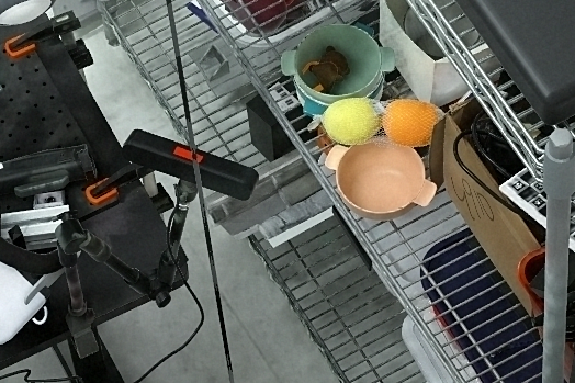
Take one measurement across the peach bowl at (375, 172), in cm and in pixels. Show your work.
True size ≈ 12.4 cm
Edges: (340, 195), (420, 156)
Size in the image = sqrt((420 - 340)^2 + (195 - 156)^2) = 89 px
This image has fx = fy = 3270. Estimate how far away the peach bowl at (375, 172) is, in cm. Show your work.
Distance from the camera = focal length * true size / size in the image = 3270 * 12.4 / 89 = 455.6 cm
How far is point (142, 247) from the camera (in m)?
4.381
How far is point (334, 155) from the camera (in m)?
4.416
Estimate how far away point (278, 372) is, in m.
5.117
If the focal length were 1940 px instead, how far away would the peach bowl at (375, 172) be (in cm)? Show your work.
Distance from the camera = focal length * true size / size in the image = 1940 * 12.4 / 89 = 270.3 cm
